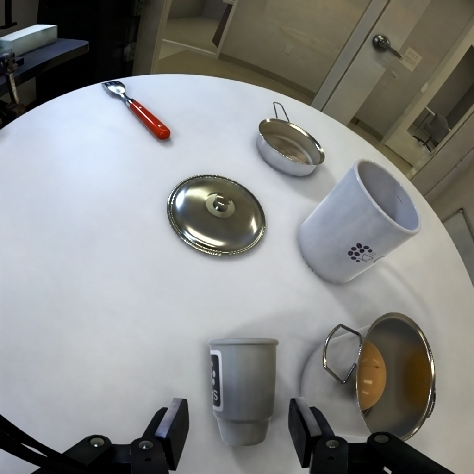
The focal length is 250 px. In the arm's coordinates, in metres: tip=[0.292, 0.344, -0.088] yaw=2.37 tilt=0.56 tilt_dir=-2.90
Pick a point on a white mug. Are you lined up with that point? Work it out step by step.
White mug: pixel (328, 236)
Going straight down, the gripper lands at: (235, 408)
Error right in the image ≈ 0.082 m
Error up in the image ≈ 0.128 m
Image right, in the arm's axes = (cos(yaw), sin(yaw)) = (cos(2.37), sin(2.37)) = (-0.717, 0.697)
Image up, in the arm's axes = (-sin(yaw), cos(yaw)) = (-0.697, -0.717)
Move = error right × image right + error up × image up = 0.082 × (-0.717, 0.697) + 0.128 × (-0.697, -0.717) = (-0.148, -0.035) m
New position = tip + move = (0.292, 0.344) + (-0.148, -0.035) = (0.144, 0.309) m
Distance to move = √((-0.148)² + (-0.035)²) = 0.152 m
Lined up (within 0.02 m)? 0.152 ≥ 0.02, so no
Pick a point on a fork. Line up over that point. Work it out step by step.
Fork: pixel (144, 116)
Going straight down, the gripper lands at: (235, 408)
Error right in the image ≈ -0.111 m
Error up in the image ≈ 0.284 m
Image right, in the arm's axes = (cos(yaw), sin(yaw)) = (cos(2.37), sin(2.37)) = (-0.717, 0.697)
Image up, in the arm's axes = (-sin(yaw), cos(yaw)) = (-0.697, -0.717)
Move = error right × image right + error up × image up = -0.111 × (-0.717, 0.697) + 0.284 × (-0.697, -0.717) = (-0.118, -0.281) m
New position = tip + move = (0.292, 0.344) + (-0.118, -0.281) = (0.174, 0.063) m
Distance to move = √((-0.118)² + (-0.281)²) = 0.305 m
Lined up before moving (within 0.02 m)? 0.305 ≥ 0.02, so no
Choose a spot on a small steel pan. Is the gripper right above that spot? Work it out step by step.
Small steel pan: pixel (282, 152)
Going straight down, the gripper lands at: (235, 408)
Error right in the image ≈ 0.078 m
Error up in the image ≈ 0.294 m
Image right, in the arm's axes = (cos(yaw), sin(yaw)) = (cos(2.37), sin(2.37)) = (-0.717, 0.697)
Image up, in the arm's axes = (-sin(yaw), cos(yaw)) = (-0.697, -0.717)
Move = error right × image right + error up × image up = 0.078 × (-0.717, 0.697) + 0.294 × (-0.697, -0.717) = (-0.261, -0.156) m
New position = tip + move = (0.292, 0.344) + (-0.261, -0.156) = (0.031, 0.188) m
Distance to move = √((-0.261)² + (-0.156)²) = 0.304 m
Lined up (within 0.02 m)? 0.304 ≥ 0.02, so no
